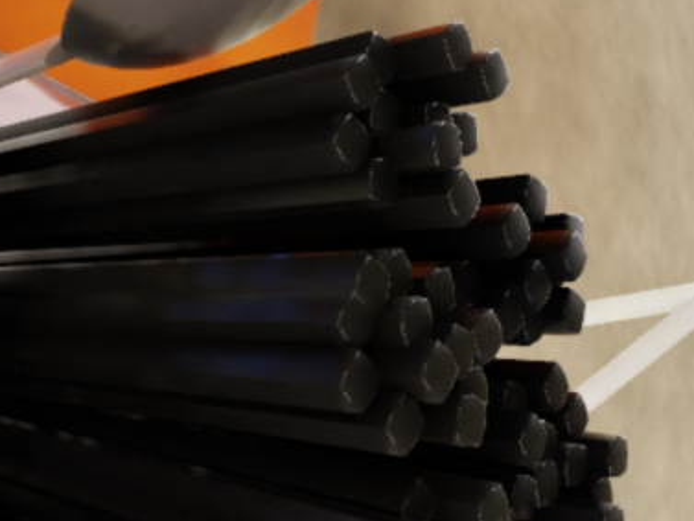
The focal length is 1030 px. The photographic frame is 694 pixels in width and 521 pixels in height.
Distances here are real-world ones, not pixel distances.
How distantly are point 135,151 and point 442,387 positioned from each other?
0.07 m

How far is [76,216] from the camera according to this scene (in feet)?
0.58

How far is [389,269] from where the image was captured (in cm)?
13.4

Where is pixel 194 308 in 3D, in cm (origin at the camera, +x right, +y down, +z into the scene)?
(-2.1, 0.7, 14.4)

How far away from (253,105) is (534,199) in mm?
43

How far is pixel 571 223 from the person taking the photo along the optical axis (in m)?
0.16

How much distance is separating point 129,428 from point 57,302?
0.084ft

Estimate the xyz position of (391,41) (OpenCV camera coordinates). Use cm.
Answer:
(0.6, -3.1, 14.2)

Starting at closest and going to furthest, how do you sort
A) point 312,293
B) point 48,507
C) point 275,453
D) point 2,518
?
point 312,293
point 275,453
point 48,507
point 2,518

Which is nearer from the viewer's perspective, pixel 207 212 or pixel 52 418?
pixel 207 212

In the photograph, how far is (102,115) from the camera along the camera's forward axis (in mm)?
173

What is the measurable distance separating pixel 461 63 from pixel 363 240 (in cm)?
3.4

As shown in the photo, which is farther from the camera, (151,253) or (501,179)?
(151,253)

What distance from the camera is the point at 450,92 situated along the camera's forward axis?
14.2cm

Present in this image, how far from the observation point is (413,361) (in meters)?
0.13

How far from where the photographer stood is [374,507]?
0.14 meters

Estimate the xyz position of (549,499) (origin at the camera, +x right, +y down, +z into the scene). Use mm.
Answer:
(30, 36, 156)

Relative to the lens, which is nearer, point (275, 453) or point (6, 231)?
point (275, 453)

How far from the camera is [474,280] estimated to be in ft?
0.49

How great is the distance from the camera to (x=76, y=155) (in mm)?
172

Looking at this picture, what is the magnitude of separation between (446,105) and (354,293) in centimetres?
3.3

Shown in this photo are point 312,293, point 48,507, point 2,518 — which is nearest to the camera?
point 312,293
